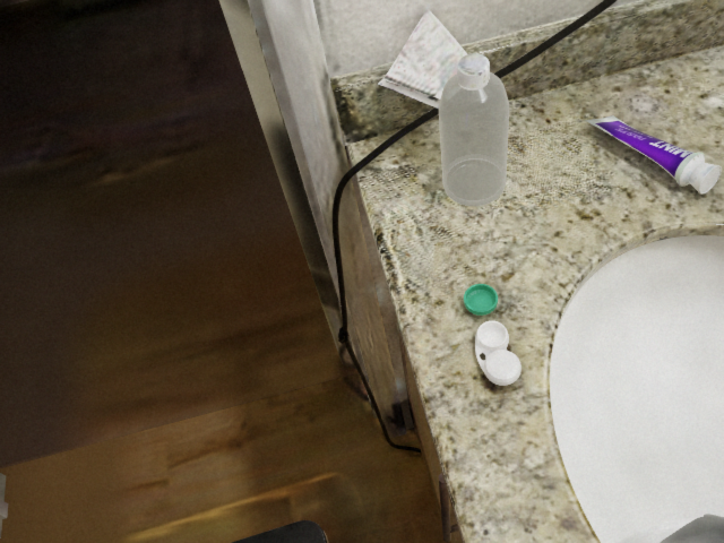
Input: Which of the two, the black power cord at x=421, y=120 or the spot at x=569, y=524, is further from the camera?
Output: As for the black power cord at x=421, y=120 and the spot at x=569, y=524, the farther away is the black power cord at x=421, y=120.
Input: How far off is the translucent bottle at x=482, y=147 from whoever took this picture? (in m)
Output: From the viewpoint of this photo, the translucent bottle at x=482, y=147 is 0.662 m away.
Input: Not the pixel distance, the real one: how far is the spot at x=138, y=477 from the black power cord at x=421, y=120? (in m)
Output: The spot at x=138, y=477 and the black power cord at x=421, y=120 sit about 1.189 m from each other.
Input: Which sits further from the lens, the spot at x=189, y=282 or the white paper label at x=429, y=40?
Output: As for the white paper label at x=429, y=40 and the spot at x=189, y=282, the farther away is the spot at x=189, y=282.
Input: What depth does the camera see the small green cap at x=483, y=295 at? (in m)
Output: The estimated depth of the small green cap at x=483, y=295 from the camera is 0.670 m.
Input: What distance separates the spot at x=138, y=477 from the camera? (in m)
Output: Along the camera's viewing axis, the spot at x=138, y=477 is 1.577 m out.
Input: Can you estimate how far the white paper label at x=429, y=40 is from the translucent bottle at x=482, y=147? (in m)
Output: The distance from the translucent bottle at x=482, y=147 to the white paper label at x=429, y=40 is 0.138 m.
